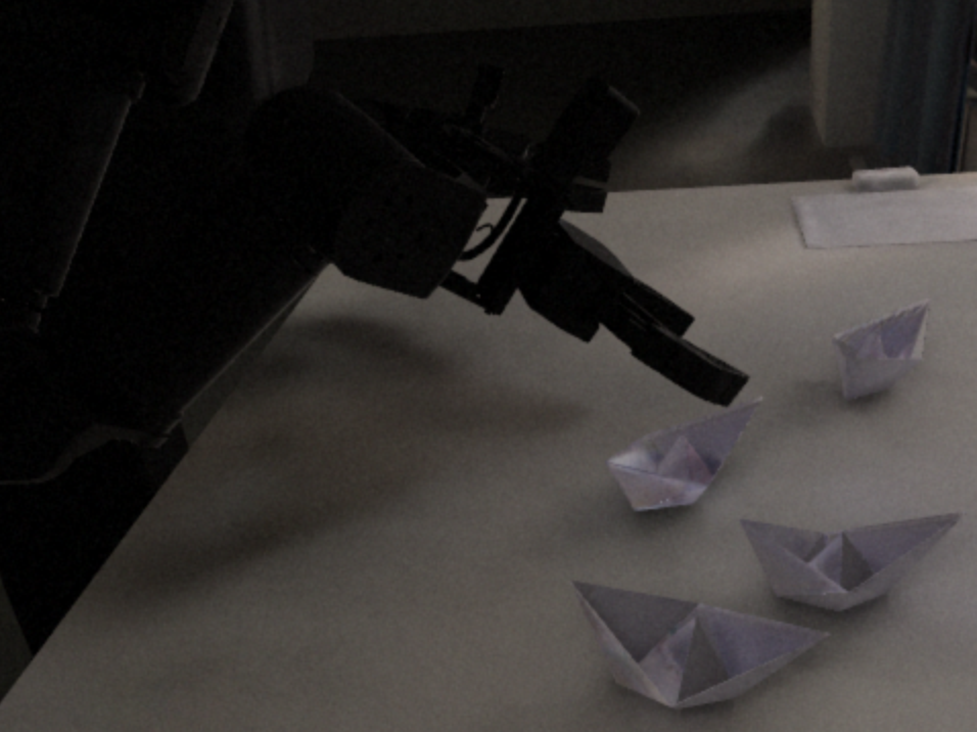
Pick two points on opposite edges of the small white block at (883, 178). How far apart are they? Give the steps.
Real span: about 9.6 cm
Opposite edges: (852, 181), (917, 176)
Span in pixels = sqrt((917 - 852)^2 + (181 - 176)^2) = 65 px
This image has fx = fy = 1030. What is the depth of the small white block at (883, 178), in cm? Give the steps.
Depth = focal length * real span / span in pixels = 1030 * 9.6 / 65 = 152.1 cm
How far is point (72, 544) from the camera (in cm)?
105.1
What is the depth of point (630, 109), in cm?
67.1
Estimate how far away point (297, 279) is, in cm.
60.9
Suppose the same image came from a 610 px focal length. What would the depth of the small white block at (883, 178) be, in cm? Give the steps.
Depth = focal length * real span / span in pixels = 610 * 9.6 / 65 = 90.1 cm
